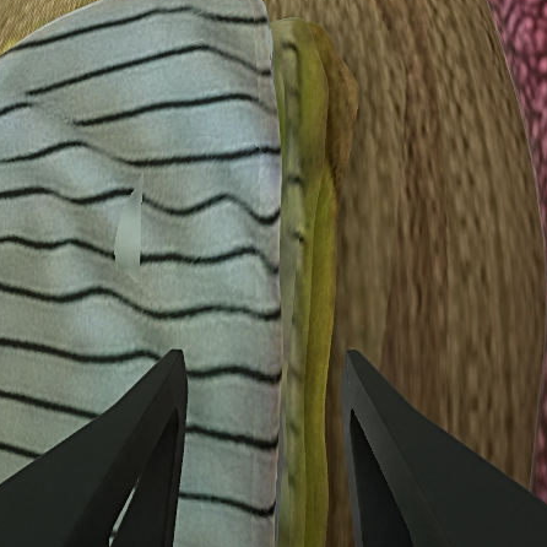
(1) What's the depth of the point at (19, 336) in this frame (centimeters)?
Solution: Close to 16.2cm.
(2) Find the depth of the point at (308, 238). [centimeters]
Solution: I'd estimate 18.4cm.
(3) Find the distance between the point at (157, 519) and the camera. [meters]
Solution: Around 0.093m.
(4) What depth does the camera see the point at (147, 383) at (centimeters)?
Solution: That's 9.4cm.
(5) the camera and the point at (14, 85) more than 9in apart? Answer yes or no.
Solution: No.
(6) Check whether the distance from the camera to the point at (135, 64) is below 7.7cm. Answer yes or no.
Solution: No.
